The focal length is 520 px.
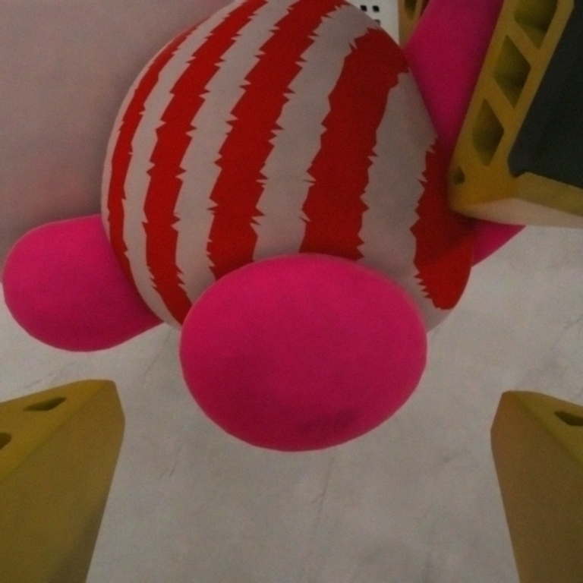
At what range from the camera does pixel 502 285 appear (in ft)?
0.993

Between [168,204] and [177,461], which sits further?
[177,461]

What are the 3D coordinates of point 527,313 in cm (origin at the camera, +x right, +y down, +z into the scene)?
(13.2, 1.2, 28.9)

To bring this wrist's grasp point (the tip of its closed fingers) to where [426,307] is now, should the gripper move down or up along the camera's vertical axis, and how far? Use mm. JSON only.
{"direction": "up", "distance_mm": 18}

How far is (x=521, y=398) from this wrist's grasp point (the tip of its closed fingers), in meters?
0.038

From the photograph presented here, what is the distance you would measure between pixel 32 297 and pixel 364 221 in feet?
0.250

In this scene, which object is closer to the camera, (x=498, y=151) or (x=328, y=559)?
(x=498, y=151)

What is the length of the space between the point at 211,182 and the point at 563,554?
85mm

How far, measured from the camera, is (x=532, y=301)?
0.293m

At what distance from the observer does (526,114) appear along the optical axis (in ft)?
0.259

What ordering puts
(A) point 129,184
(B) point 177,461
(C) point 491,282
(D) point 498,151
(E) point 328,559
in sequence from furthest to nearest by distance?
(C) point 491,282 → (B) point 177,461 → (E) point 328,559 → (A) point 129,184 → (D) point 498,151

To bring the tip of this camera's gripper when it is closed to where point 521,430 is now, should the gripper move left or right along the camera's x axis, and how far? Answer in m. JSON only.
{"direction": "right", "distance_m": 0.035}

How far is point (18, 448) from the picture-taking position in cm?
7.0

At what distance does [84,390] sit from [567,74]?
0.286 feet

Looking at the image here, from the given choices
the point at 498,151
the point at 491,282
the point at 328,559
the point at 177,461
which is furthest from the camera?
the point at 491,282

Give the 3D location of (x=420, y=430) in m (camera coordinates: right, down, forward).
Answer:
(0.065, 0.070, 0.261)

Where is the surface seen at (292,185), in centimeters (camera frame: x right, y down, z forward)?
(0.0, -2.1, 10.2)

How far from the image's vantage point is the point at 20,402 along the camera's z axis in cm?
8.3

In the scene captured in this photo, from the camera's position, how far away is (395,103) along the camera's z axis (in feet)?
0.351

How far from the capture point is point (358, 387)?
0.098 m

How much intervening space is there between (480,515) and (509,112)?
0.204m

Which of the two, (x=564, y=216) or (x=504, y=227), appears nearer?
(x=564, y=216)

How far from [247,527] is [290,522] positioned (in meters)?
0.021

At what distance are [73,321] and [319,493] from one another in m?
0.173

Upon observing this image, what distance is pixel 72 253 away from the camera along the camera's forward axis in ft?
0.385

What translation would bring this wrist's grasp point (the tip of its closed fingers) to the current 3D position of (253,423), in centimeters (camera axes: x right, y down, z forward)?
(-1.0, 0.4, 0.1)

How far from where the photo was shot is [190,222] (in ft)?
0.345
